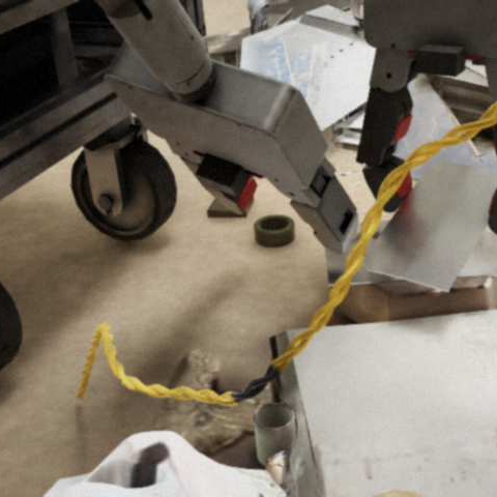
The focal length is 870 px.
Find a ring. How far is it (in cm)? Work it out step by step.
Pixel: (279, 236)
Endpoints: (253, 230), (294, 230)
Span in the image = 294 − 253 = 41 px
Actual span ≈ 5.3 cm
Distance from the camera = focal length × actual span / span in the image = 870 × 5.3 / 41 = 112.5 cm
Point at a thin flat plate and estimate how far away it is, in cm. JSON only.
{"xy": [436, 226], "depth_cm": 90.8}
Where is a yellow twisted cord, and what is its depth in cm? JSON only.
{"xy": [441, 143], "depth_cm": 43.8}
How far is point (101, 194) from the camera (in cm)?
109.4
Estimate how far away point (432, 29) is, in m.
0.84
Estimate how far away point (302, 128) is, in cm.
70.8
